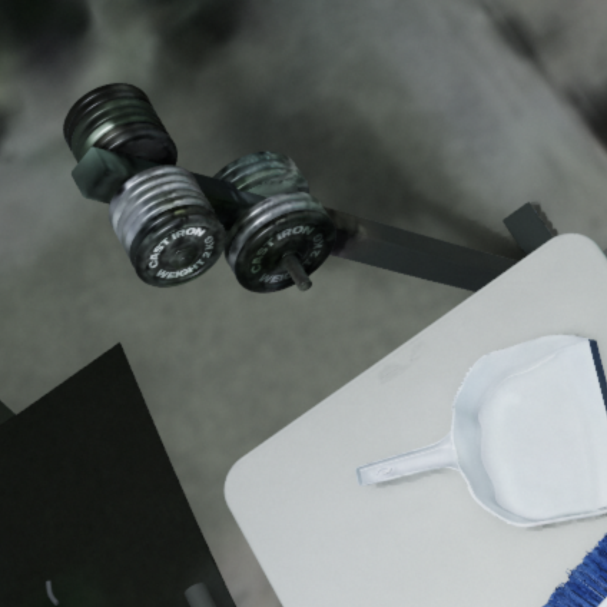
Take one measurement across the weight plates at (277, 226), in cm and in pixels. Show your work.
Physical size ≈ 20.2 cm
Edge pixels: (268, 152), (286, 289)
Apparent size = √((286 - 268)² + (289 - 152)²) = 138 px
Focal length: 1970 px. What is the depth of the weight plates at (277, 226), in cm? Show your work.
Depth = focal length × physical size / apparent size = 1970 × 20.2 / 138 = 288.4 cm
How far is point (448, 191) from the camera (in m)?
3.736
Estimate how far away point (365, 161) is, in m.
3.824
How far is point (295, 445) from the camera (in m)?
2.663
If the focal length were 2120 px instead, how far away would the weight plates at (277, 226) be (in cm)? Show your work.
Depth = focal length × physical size / apparent size = 2120 × 20.2 / 138 = 310.3 cm
